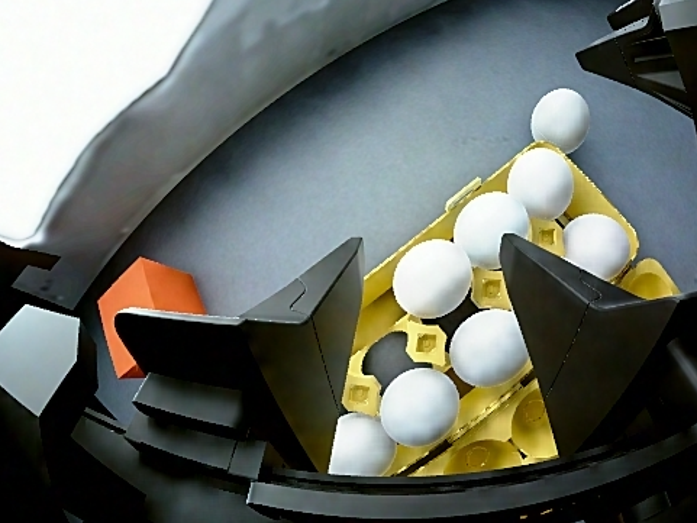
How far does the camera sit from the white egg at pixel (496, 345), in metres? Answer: 0.125 m or so.
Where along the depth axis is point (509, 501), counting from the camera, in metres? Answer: About 0.026 m.
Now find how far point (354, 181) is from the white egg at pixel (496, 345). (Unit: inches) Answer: Roughly 5.7 in.
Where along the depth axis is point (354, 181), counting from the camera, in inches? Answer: I'd say 8.7 in.
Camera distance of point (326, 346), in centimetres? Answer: About 7.2 cm from the camera.
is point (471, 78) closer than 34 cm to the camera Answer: yep
